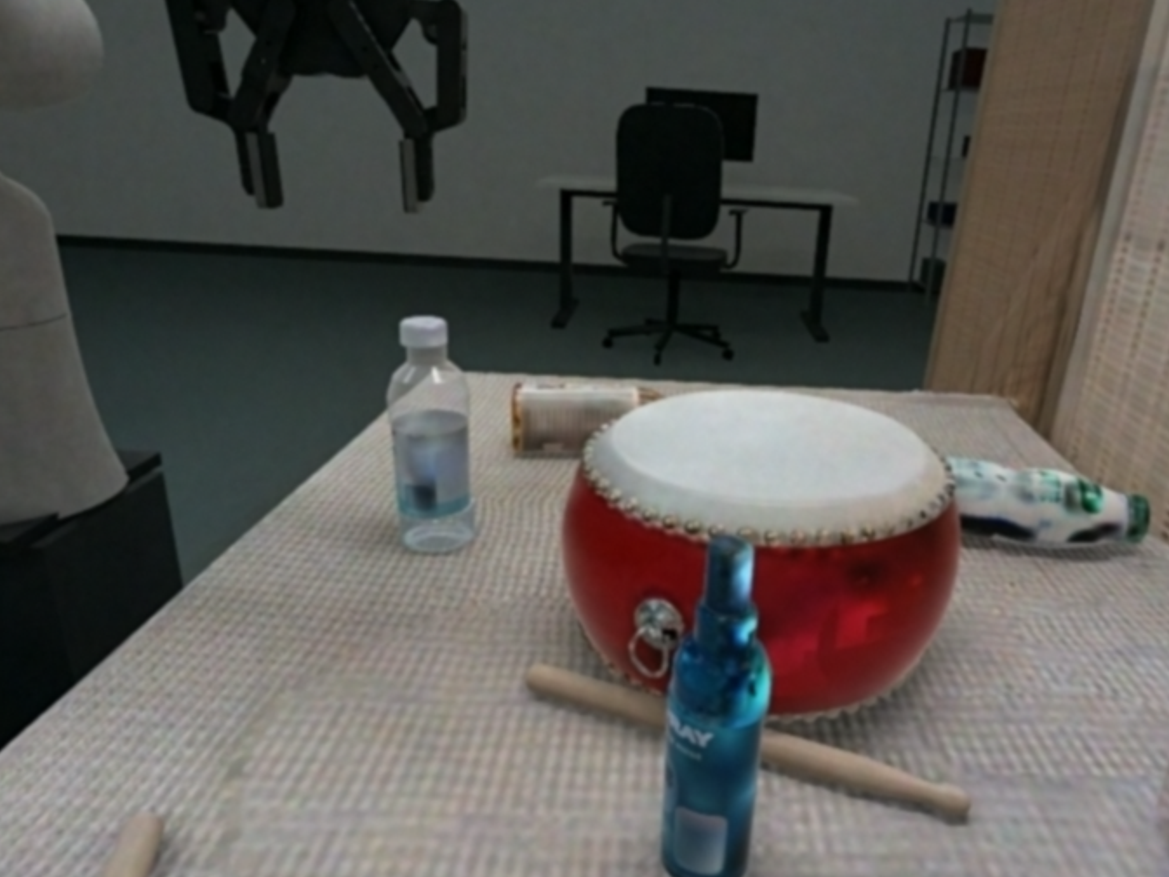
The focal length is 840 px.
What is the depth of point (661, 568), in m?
0.42
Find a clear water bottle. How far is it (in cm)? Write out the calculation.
Position in the image: (427, 437)
Endpoints: (425, 348), (435, 551)
Span in the image = sqrt((435 - 425)**2 + (551 - 348)**2) = 203 px
True span ~ 14.7 cm
Distance = focal length * true span / span in the image = 840 * 14.7 / 203 = 60.8 cm
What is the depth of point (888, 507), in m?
0.42
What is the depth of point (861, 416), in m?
0.54
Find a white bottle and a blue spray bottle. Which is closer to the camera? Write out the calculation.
White bottle: at (1065, 505), depth ~ 64.0 cm
Blue spray bottle: at (719, 705), depth ~ 31.7 cm
Compare the depths: 31.7 < 64.0
Answer: blue spray bottle
